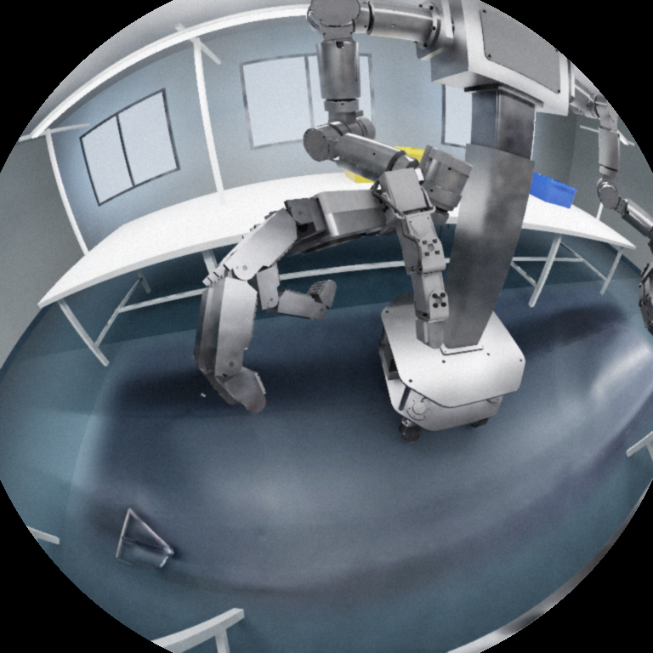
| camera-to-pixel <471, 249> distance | 550 millimetres |
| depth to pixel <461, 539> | 597 millimetres |
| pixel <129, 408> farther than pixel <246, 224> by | 216 millimetres |
